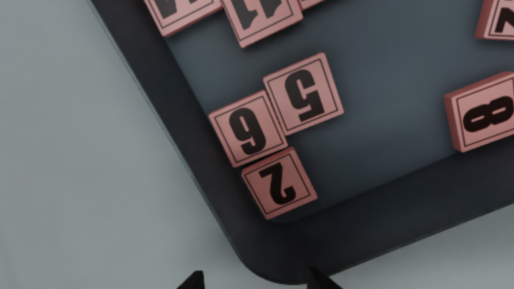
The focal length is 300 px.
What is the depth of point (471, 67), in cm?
14.4
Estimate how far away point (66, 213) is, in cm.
17.7
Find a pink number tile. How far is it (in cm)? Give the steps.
Location: (268, 187)
Edge pixels: (253, 197), (305, 171)
Apparent size = √((305 - 253)² + (197 - 171)²) = 58 px
Actual size ≈ 3.0 cm
Distance from the camera = focal length · actual size / apparent size = 300 · 3.0 / 58 = 15.5 cm
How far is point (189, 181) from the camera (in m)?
0.170
